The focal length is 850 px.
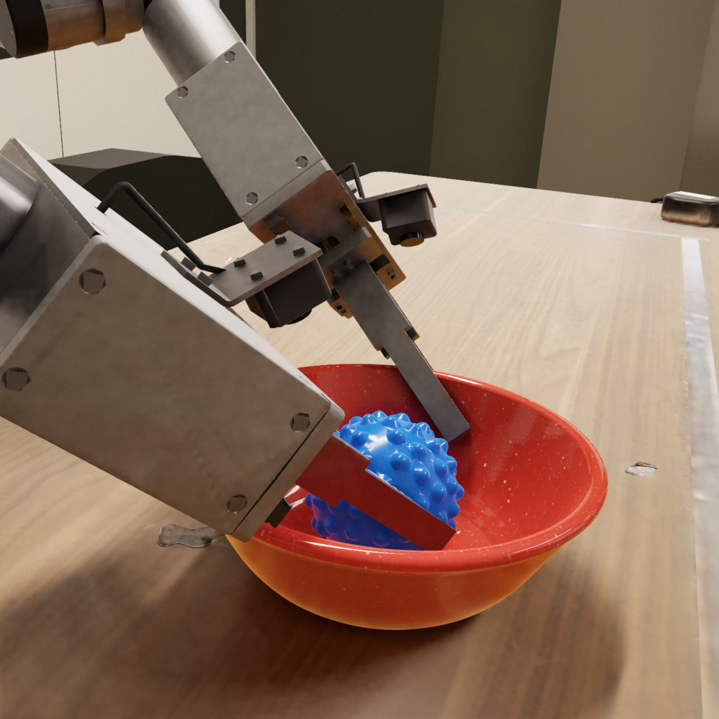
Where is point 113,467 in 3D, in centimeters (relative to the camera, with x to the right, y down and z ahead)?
(-5.6, 2.4, 19.2)

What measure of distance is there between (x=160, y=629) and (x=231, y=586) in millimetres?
34

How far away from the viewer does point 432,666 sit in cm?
29.3

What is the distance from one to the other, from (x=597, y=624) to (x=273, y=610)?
122mm

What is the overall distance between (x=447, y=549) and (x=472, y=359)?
233 mm

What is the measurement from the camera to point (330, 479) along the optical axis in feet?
0.916

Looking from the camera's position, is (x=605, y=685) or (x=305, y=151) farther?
(x=305, y=151)

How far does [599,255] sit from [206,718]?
0.708 m

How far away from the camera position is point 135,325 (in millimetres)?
183

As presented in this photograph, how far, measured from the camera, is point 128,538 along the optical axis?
0.354 meters

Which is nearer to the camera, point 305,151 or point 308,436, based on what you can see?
point 308,436

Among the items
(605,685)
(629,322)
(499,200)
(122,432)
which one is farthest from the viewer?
(499,200)

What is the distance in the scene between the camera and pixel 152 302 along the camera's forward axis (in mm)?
183

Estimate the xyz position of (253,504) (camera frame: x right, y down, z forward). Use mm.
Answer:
(-27, 36, 213)

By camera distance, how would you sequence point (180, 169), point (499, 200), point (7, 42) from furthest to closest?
point (180, 169) > point (499, 200) > point (7, 42)

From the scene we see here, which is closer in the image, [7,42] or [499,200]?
[7,42]

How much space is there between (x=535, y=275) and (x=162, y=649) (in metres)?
0.569

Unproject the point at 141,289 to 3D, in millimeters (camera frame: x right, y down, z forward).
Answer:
(-46, -15, 180)

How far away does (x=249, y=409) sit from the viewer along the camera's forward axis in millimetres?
203

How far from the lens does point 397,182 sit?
47.73 inches

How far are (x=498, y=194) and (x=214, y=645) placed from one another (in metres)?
0.963

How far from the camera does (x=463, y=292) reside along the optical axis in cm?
71.7

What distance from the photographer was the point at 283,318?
276 mm
